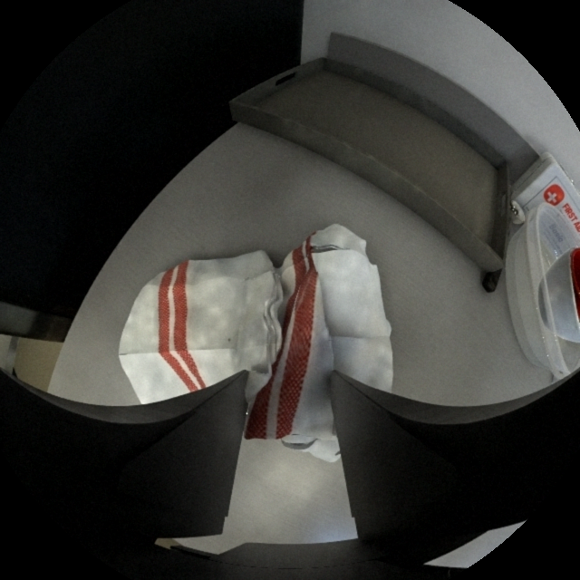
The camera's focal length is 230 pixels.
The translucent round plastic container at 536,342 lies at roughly 15.3 centimeters from the camera.
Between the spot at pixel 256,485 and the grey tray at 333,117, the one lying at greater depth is the grey tray at 333,117.
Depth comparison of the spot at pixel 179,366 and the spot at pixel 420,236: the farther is the spot at pixel 420,236.
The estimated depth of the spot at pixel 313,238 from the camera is 14.4 centimeters.
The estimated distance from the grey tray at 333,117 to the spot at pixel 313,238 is 25.4 centimeters.
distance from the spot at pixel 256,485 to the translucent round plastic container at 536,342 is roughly 35.8 centimeters
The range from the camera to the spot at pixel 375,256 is 21.8 centimeters.
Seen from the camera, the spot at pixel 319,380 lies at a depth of 10.2 centimeters.
